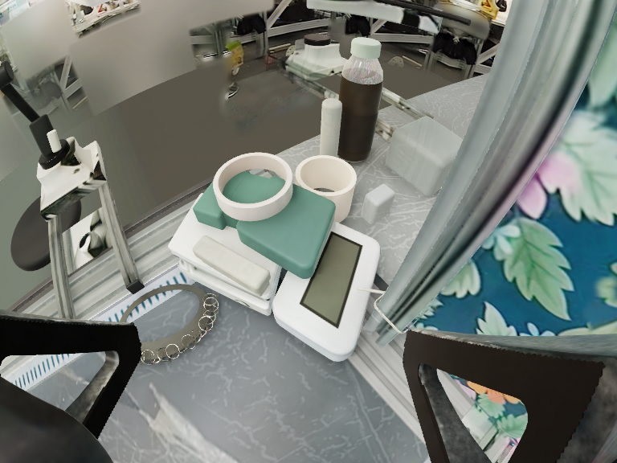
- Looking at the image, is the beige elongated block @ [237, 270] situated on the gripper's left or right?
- Left
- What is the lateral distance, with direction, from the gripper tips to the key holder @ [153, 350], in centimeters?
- Left: 16.5cm
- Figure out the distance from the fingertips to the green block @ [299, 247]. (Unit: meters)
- 0.204m
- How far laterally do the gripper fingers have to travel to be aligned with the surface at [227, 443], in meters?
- Left: 0.068m
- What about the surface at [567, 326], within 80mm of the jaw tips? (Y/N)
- N
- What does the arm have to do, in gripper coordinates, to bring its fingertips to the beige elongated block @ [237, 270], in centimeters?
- Left: 5.4cm; down: 1.5cm; forward: 18.6cm
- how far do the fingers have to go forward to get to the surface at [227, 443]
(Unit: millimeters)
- 133mm
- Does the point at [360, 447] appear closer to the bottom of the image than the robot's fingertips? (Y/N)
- Y
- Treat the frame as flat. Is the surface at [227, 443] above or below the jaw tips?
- Below
